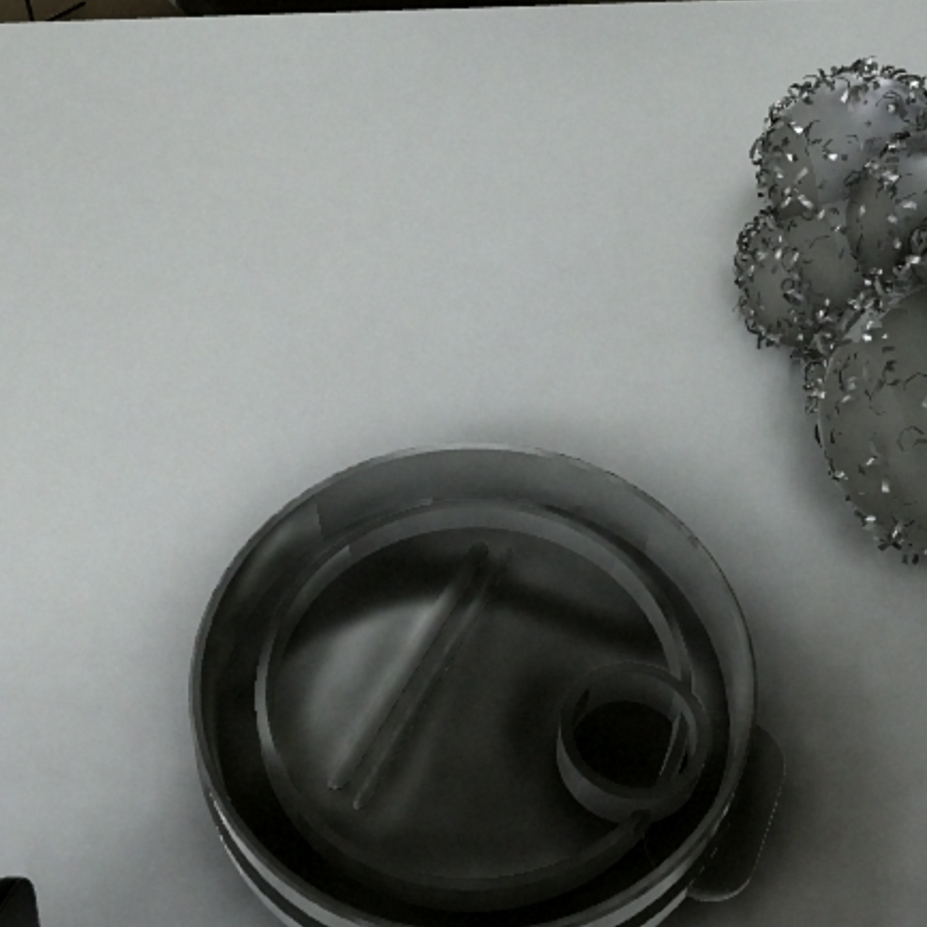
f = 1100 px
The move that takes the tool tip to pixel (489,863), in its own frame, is 0 millimetres to the left, 20 millimetres down and 24 millimetres forward.
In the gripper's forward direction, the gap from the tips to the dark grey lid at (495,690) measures 47 millimetres.
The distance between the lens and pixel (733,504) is 202 millimetres.
